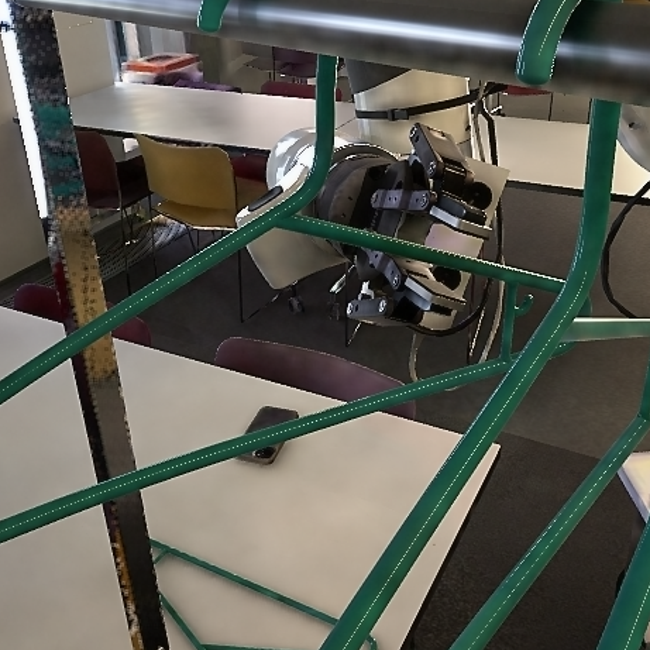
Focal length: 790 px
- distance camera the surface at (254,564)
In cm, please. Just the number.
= 118.6
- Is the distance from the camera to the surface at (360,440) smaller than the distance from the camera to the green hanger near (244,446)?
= No.
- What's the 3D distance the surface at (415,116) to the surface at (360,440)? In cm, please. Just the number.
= 89.1
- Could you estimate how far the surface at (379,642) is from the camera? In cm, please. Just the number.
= 106.5
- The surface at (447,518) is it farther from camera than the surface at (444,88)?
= Yes.
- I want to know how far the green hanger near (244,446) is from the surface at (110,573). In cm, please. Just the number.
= 88.9
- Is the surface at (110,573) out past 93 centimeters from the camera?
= Yes.
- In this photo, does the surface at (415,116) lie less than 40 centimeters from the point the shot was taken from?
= No.
